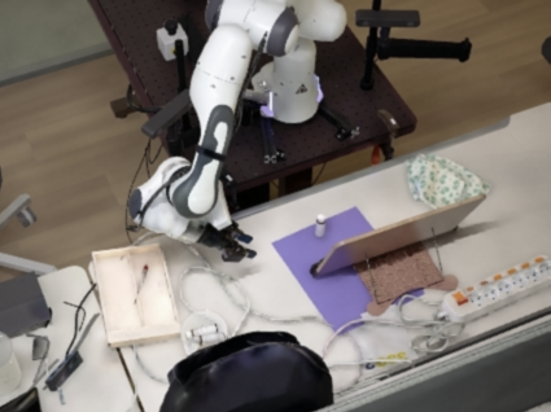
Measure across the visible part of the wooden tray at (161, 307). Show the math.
Physical size ≈ 18.7 cm
Opposite edges: (100, 301), (170, 288)
Size in the image = √((170 - 100)² + (301 - 288)²) = 71 px
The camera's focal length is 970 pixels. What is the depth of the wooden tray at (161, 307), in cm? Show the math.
Distance from the camera = focal length × physical size / size in the image = 970 × 18.7 / 71 = 255.5 cm
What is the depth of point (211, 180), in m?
2.122
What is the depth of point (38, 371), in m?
2.338
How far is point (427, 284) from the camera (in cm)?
245.3
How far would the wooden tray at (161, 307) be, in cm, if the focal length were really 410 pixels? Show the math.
Distance from the camera = focal length × physical size / size in the image = 410 × 18.7 / 71 = 108.0 cm
